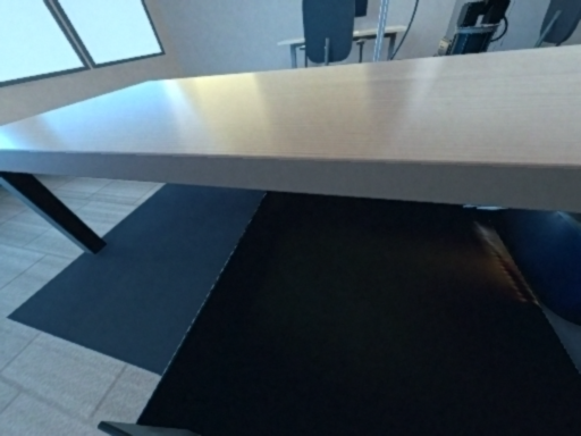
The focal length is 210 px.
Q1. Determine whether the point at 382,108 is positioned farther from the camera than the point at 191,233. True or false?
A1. false

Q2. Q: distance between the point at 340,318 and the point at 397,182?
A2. 12 centimeters

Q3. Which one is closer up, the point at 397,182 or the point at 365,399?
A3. the point at 397,182

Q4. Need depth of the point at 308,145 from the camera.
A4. 8 centimeters

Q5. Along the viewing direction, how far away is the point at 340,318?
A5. 16 centimeters

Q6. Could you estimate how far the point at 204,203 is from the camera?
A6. 29 centimeters

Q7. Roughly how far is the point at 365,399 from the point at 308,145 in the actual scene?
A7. 14 centimeters

